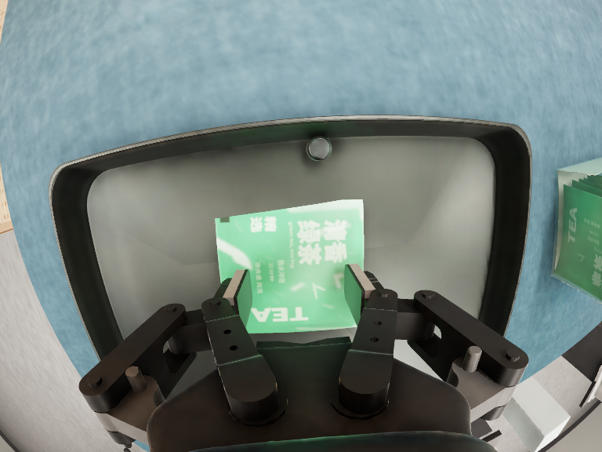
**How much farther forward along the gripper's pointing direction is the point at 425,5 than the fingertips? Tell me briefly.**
Around 0.9 in to go.

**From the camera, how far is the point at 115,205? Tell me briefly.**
Depth: 5.9 in.

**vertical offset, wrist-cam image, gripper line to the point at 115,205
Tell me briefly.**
1.8 in up.

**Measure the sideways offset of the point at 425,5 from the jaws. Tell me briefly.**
Roughly 3.5 in to the right for the point at 425,5.

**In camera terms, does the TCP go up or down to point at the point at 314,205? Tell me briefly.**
Up, toward the point at 314,205.

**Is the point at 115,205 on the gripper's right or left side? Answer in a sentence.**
The answer is left.

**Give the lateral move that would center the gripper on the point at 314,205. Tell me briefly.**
From here, 0.4 in to the right.

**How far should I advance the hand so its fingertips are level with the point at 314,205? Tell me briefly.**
Around 0.7 in forward.

